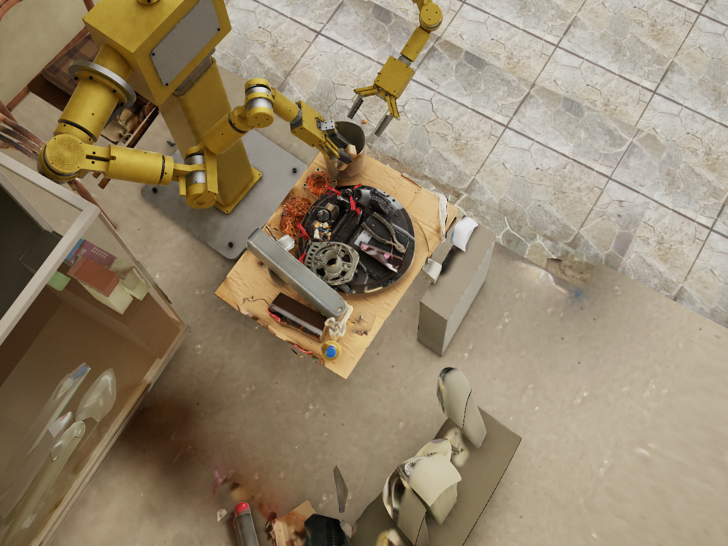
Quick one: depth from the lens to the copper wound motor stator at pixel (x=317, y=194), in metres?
2.65
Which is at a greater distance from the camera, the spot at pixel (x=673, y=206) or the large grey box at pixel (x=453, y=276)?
spot at pixel (x=673, y=206)
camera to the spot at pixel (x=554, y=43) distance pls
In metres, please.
3.45
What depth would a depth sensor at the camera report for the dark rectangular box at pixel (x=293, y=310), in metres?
2.52
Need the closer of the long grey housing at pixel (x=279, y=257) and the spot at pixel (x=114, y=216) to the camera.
long grey housing at pixel (x=279, y=257)
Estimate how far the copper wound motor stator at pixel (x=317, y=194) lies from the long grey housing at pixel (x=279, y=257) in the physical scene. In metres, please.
0.28
